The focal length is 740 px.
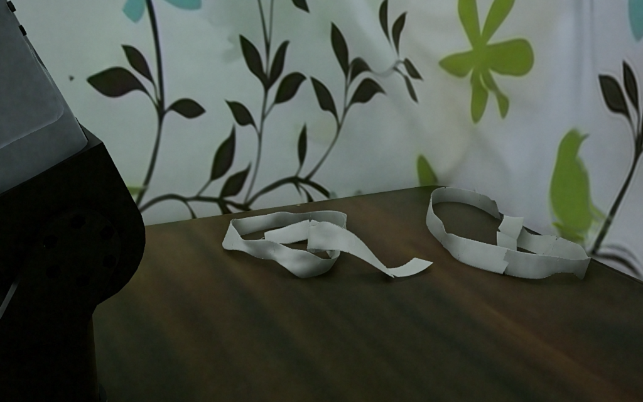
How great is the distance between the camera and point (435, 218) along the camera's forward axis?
672 millimetres

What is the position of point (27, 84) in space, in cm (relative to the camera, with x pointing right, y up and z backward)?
(-11.9, 4.7, -29.9)

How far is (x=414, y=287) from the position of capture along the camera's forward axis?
56.5 cm

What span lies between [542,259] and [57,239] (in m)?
0.387

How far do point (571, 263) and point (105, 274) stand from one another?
15.07 inches

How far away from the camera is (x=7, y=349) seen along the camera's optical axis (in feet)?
1.017

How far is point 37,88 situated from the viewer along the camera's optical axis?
30.1cm

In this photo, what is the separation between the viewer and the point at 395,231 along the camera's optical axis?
679 millimetres

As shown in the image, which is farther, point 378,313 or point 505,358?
point 378,313

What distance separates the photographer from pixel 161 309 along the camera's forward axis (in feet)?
1.713

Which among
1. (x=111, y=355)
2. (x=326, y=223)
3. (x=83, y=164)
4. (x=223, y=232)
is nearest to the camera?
(x=83, y=164)

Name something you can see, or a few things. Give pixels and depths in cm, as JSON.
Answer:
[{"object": "white ribbon", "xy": [336, 237], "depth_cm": 56.7}]

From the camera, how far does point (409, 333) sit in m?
0.498

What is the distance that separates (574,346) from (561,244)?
0.159 metres

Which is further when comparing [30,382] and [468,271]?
[468,271]

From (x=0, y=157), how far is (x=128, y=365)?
0.637 feet

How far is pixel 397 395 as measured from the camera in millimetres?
428

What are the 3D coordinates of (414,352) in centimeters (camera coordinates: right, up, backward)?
(5.9, -9.7, -47.4)
